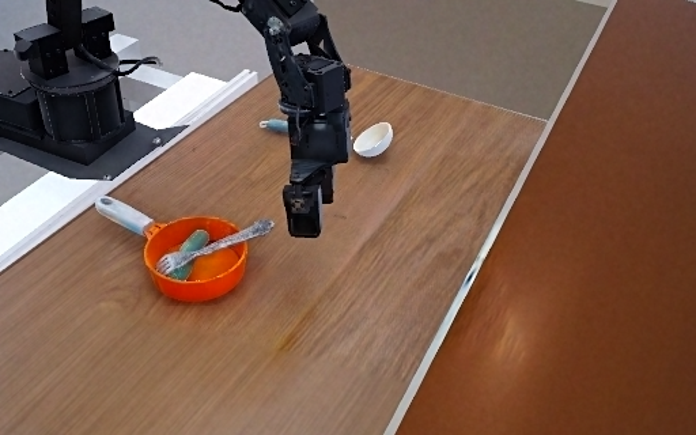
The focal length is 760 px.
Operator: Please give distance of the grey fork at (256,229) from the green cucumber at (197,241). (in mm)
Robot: ~57 mm
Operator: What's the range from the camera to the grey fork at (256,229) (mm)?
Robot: ~697 mm
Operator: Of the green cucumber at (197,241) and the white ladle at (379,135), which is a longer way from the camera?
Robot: the white ladle
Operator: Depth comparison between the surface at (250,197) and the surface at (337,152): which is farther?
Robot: the surface at (250,197)
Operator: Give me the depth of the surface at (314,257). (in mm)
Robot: ~721 mm
